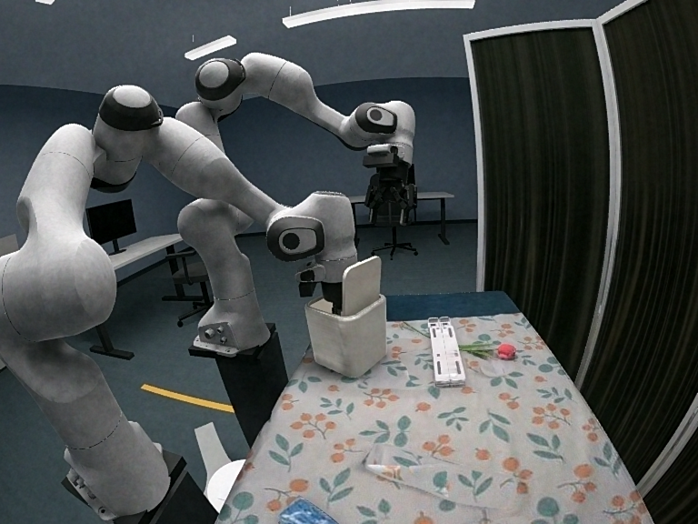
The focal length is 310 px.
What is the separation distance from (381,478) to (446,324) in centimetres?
46.6

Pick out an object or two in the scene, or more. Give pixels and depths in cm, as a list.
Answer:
- white folded laptop stand [449, 366]: 59.5 cm
- red tulip [506, 351]: 59.9 cm
- white bin [363, 320]: 59.6 cm

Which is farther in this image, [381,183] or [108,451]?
[381,183]

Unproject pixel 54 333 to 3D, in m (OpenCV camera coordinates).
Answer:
(-0.312, 0.076, 0.210)

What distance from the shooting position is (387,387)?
58.2 cm

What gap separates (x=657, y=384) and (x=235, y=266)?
1.240 metres

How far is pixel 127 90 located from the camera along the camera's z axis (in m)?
0.344

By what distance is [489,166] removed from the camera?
106.4cm

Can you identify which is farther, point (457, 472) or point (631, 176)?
point (631, 176)

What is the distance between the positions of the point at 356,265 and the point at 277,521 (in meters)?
0.457

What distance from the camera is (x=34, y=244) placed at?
7.85 inches

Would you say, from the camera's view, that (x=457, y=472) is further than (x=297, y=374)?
No

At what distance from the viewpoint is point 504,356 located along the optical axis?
60.2 centimetres

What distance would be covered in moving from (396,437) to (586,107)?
1.134 meters

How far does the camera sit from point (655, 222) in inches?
22.23

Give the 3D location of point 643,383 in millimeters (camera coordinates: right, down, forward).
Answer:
(921, 380, 584)

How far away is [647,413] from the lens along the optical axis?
53.1cm

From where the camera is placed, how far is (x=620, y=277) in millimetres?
753
